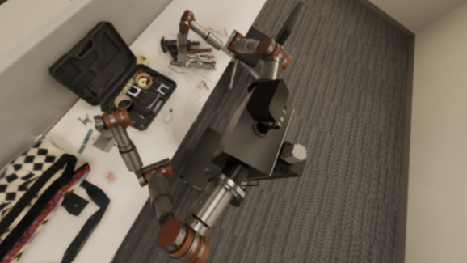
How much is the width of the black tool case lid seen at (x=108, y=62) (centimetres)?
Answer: about 36.9 centimeters
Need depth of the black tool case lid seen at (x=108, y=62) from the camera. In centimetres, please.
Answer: about 102.9 centimeters
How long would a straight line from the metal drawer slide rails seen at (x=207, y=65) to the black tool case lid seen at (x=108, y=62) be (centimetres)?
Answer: about 57.6 centimeters
